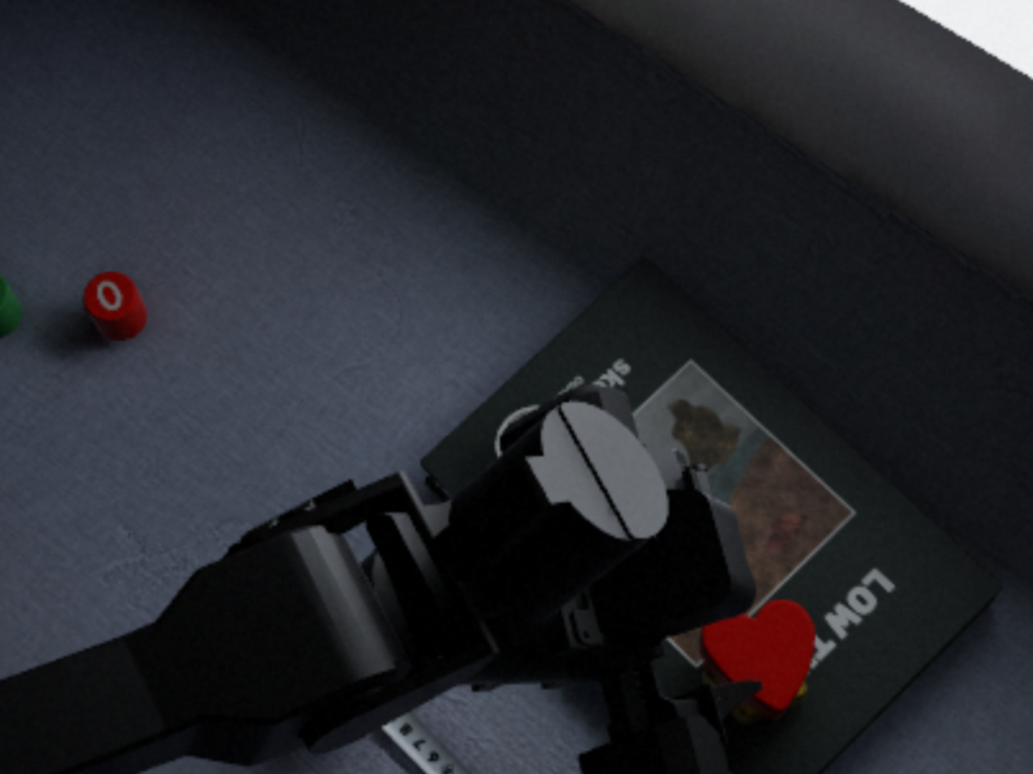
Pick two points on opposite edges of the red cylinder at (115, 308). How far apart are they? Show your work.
Actual span ~ 3.8 cm
Edges: (98, 274), (130, 338)
Span in pixels = sqrt((130 - 98)**2 + (338 - 274)**2) = 72 px
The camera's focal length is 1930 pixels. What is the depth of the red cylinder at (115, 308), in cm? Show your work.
Distance from the camera = focal length * actual span / span in pixels = 1930 * 3.8 / 72 = 101.9 cm
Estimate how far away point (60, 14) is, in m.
1.091
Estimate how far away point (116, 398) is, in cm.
102.4
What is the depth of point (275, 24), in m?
1.085
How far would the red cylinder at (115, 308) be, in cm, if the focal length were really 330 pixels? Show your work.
Distance from the camera = focal length * actual span / span in pixels = 330 * 3.8 / 72 = 17.4 cm
